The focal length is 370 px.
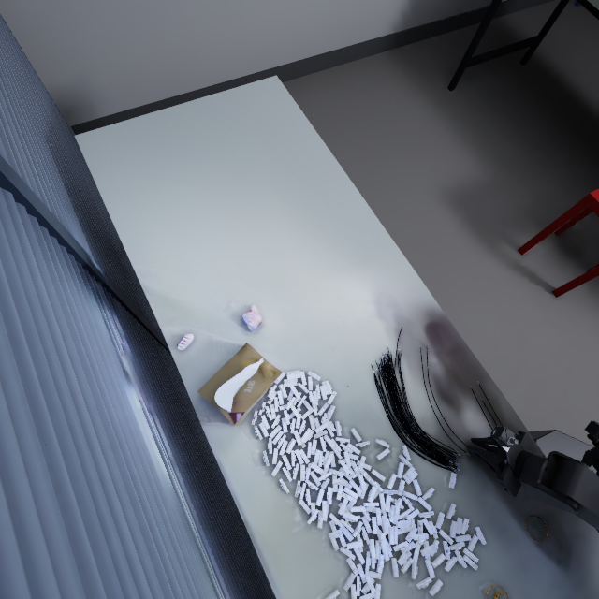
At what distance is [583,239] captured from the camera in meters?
1.94

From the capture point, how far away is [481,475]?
29.68 inches

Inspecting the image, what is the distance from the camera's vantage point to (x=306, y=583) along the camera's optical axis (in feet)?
2.16

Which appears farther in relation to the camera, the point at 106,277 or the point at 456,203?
the point at 456,203

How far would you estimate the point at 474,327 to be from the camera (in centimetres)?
169.2

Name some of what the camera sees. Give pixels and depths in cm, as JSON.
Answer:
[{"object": "stool", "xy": [557, 226], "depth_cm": 163.5}, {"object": "brown box", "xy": [230, 385], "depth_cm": 68.6}]

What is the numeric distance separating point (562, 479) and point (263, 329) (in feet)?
1.95

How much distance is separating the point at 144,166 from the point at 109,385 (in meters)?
0.61

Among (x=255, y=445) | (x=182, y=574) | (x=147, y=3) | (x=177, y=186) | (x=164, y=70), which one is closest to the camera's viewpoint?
(x=182, y=574)

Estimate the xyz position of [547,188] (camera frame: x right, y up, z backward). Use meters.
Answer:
(1.360, 0.609, -2.046)

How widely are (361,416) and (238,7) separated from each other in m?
1.86

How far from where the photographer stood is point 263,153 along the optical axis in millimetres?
1009

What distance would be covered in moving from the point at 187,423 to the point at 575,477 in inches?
37.54

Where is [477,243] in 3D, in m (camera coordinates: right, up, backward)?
(0.893, 0.279, -1.865)

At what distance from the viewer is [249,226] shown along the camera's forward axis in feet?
3.02

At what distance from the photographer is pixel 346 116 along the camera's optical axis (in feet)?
6.91

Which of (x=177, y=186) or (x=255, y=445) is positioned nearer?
(x=255, y=445)

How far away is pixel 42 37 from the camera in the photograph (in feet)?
4.69
